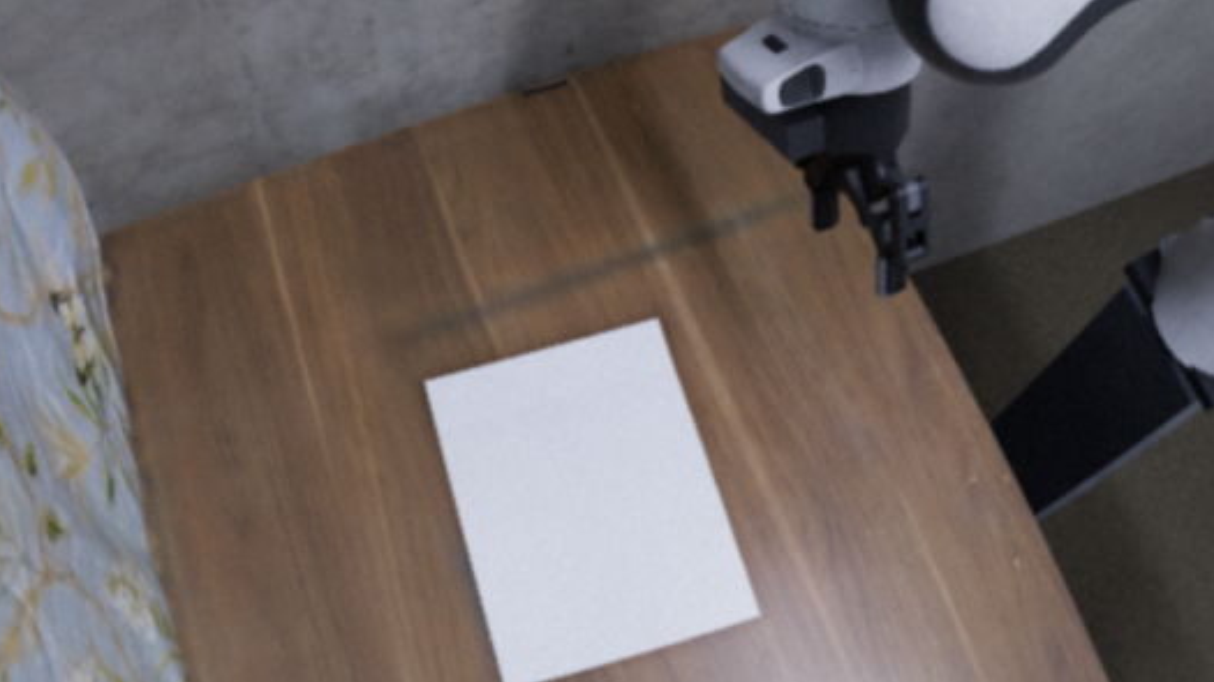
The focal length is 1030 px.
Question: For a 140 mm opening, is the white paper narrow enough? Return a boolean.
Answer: false

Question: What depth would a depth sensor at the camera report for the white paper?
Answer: 858 mm

